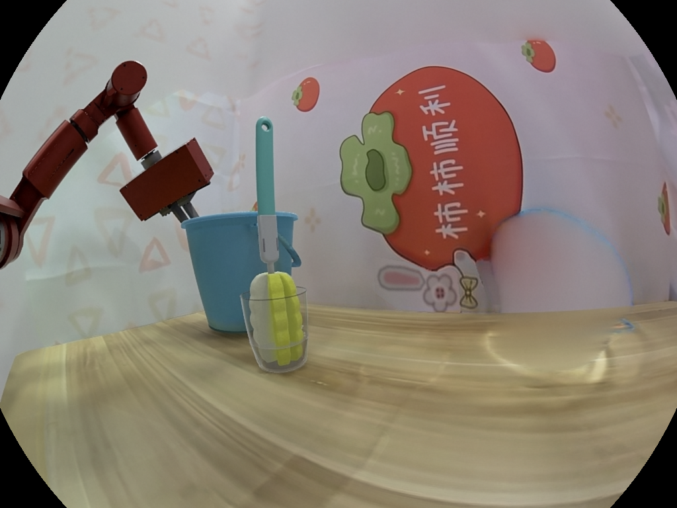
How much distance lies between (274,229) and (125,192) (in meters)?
0.311

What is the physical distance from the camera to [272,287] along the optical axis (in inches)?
9.72

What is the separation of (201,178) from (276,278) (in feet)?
0.735

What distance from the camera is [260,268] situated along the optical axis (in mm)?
355

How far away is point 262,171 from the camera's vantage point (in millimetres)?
258

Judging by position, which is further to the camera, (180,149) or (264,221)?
(180,149)

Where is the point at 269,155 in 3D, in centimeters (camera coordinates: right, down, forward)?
(-7.7, -10.9, 26.3)

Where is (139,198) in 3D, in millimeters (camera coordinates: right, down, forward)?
(-338, -95, 338)

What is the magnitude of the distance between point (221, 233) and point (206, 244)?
3.0 centimetres

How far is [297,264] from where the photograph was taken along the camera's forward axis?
1.412ft

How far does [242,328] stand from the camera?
354mm

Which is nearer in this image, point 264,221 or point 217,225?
point 264,221

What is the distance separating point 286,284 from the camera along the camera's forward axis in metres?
0.258

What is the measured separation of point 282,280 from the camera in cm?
25.9

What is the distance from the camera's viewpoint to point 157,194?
34.3 cm

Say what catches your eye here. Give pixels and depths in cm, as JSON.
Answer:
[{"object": "clear glass tumbler", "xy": [286, 335], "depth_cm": 24.2}, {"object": "sponge brush", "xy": [268, 226], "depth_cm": 26.3}]

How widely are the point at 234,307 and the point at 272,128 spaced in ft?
0.817

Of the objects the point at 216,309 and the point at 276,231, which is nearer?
the point at 276,231
